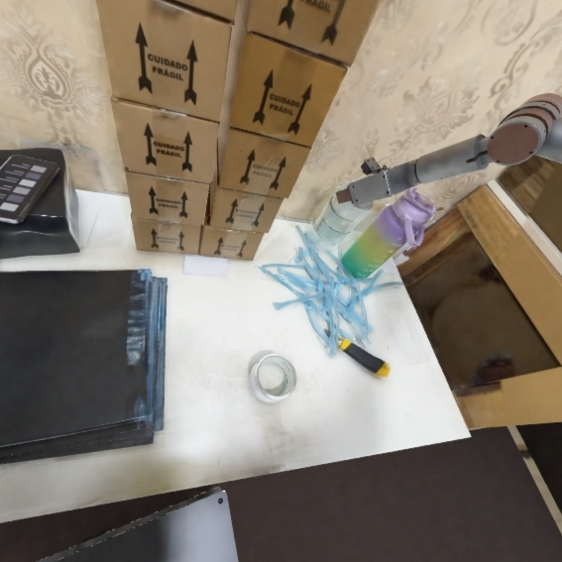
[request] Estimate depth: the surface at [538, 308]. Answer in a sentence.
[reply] I'd say 70.9 centimetres.
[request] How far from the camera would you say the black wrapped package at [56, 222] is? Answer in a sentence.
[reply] I'd say 48.3 centimetres.
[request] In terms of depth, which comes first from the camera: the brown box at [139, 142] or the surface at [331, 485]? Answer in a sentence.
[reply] The nearer one is the brown box at [139, 142].
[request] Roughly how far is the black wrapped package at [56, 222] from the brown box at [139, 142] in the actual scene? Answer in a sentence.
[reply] I get 25.1 centimetres.
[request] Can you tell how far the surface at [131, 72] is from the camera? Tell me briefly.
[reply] Around 32.5 centimetres.
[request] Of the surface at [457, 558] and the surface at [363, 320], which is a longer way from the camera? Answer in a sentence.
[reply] The more distant is the surface at [457, 558].
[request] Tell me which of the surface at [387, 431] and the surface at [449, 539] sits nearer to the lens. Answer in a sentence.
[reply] The surface at [387, 431] is nearer.
